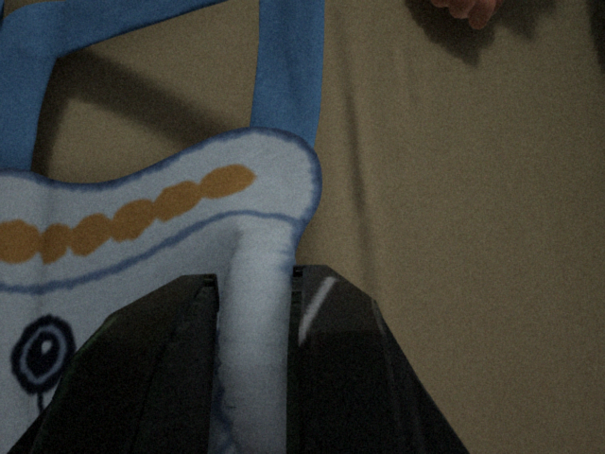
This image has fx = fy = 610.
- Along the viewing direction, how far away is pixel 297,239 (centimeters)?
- 9.4cm
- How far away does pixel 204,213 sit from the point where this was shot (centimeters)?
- 10.9cm
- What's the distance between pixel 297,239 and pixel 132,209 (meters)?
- 0.046m
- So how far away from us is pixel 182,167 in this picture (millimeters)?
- 123mm
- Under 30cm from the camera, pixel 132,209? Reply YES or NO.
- YES
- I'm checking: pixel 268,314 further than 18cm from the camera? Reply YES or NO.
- NO
